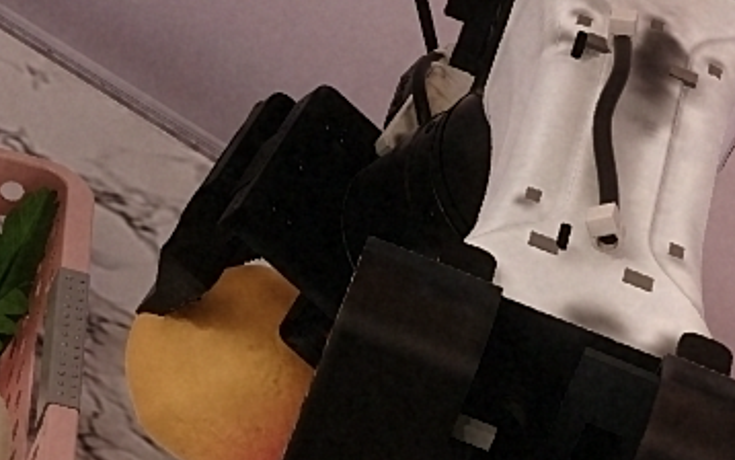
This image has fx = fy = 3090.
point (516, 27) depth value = 30.2 inches
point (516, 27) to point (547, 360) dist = 6.3 inches
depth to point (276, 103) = 37.6 inches
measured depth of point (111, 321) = 48.3 inches
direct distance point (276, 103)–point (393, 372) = 14.3 inches
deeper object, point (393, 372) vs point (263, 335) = point (263, 335)
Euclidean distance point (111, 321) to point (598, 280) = 24.0 inches
